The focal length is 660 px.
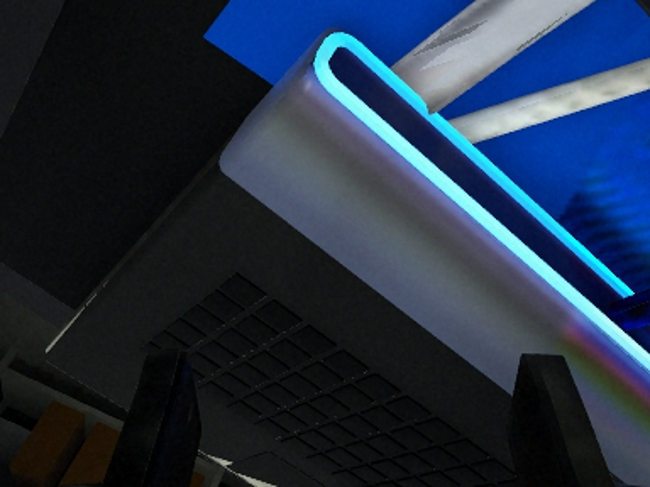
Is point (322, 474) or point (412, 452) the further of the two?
point (322, 474)

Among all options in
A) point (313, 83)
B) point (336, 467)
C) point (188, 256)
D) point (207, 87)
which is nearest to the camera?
point (313, 83)

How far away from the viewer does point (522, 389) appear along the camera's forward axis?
0.112 m

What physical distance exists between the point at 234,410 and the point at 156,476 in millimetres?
271

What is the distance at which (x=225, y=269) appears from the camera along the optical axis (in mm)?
265

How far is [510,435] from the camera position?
12.0cm

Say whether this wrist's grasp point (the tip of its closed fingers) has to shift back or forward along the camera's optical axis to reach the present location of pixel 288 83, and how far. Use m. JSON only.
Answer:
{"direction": "forward", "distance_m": 0.070}

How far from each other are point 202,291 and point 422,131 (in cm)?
12.8

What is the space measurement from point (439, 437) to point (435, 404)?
1.03 inches

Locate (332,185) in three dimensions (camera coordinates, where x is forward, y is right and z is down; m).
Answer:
(0.210, 0.002, -0.019)

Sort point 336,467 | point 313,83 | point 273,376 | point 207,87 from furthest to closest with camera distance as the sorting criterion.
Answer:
1. point 336,467
2. point 273,376
3. point 207,87
4. point 313,83

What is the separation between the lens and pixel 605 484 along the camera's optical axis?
0.089 m

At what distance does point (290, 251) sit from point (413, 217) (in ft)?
0.180

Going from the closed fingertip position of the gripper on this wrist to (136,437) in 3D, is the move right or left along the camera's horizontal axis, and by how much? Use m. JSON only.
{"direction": "left", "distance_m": 0.033}

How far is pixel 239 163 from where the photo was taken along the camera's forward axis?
0.713ft

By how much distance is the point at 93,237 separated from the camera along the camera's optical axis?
346 millimetres

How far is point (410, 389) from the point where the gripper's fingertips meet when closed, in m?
0.172

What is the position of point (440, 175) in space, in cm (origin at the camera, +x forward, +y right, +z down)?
(19.6, 3.5, -2.1)

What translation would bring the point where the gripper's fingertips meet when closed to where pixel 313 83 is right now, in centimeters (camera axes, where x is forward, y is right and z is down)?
(6.4, -0.9, -7.0)

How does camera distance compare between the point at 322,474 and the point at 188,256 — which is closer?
the point at 188,256

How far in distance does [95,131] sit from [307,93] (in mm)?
134

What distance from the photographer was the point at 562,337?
227mm

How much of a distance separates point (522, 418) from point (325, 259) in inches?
5.28

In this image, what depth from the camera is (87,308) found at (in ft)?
1.100

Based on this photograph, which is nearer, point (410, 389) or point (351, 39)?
point (351, 39)

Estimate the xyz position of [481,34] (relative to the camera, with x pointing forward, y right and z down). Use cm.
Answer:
(18.4, 4.4, -5.9)

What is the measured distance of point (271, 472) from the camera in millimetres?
410
